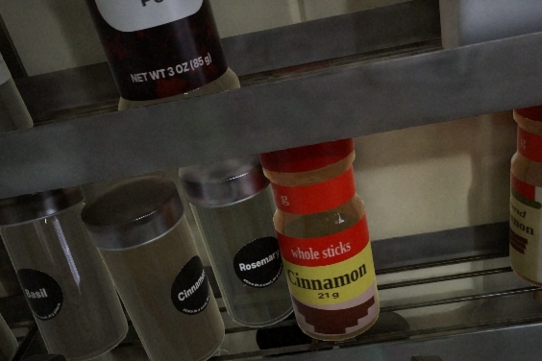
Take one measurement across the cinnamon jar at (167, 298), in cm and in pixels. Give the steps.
Real size ≈ 4.2 cm
Edges: (128, 313), (209, 283)
Size in the image = √((209 - 128)² + (313 - 283)²) = 86 px
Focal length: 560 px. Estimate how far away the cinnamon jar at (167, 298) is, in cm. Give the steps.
Depth = focal length · real size / size in the image = 560 · 4.2 / 86 = 27.3 cm
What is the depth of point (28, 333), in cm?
31.2
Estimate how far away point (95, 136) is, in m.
0.204
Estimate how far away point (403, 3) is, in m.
0.256
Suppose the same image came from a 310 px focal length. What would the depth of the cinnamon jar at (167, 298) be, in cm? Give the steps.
Depth = focal length · real size / size in the image = 310 · 4.2 / 86 = 15.1 cm
